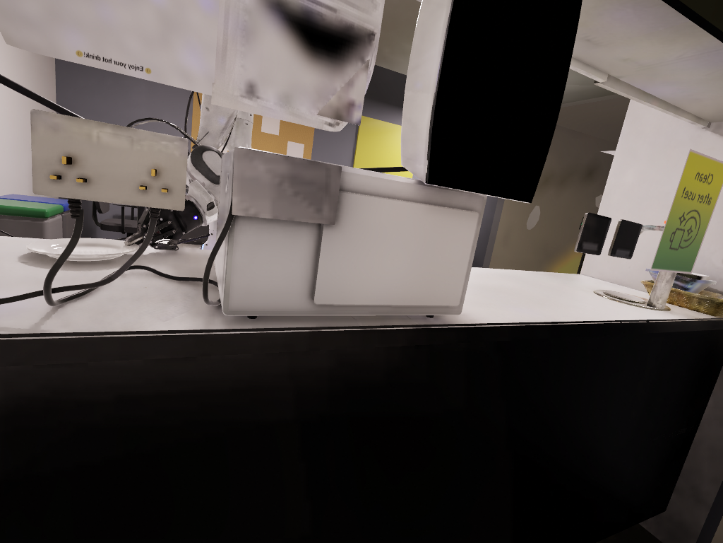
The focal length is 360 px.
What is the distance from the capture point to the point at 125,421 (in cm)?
48.3

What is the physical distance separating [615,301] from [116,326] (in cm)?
134.6

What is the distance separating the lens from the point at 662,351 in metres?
1.05

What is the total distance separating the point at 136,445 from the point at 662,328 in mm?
1255

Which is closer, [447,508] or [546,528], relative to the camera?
[447,508]

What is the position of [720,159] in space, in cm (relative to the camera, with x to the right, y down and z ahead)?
(127.1, -39.6, 128.5)

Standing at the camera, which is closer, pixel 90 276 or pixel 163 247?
pixel 90 276

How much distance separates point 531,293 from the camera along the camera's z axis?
1096mm

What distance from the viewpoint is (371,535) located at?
0.74 m

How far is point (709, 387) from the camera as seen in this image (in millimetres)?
1254

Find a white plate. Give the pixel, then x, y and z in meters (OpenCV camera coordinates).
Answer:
(109, 252), at (-0.555, -0.043, 0.799)

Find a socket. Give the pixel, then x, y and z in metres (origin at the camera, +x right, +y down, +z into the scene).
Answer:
(126, 161), at (-0.266, -0.125, 0.412)

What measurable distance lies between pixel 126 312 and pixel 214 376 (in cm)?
15.8

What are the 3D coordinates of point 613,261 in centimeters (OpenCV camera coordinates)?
(110.4, -4.5, 159.2)

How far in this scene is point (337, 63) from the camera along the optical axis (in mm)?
479

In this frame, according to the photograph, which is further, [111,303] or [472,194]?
[472,194]

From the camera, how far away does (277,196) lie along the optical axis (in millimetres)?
490

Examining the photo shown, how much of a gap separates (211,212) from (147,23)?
56.1 centimetres

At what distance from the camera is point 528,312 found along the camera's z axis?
0.87 m

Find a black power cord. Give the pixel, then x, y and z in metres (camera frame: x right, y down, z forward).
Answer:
(77, 235), at (-0.332, -0.043, 0.424)
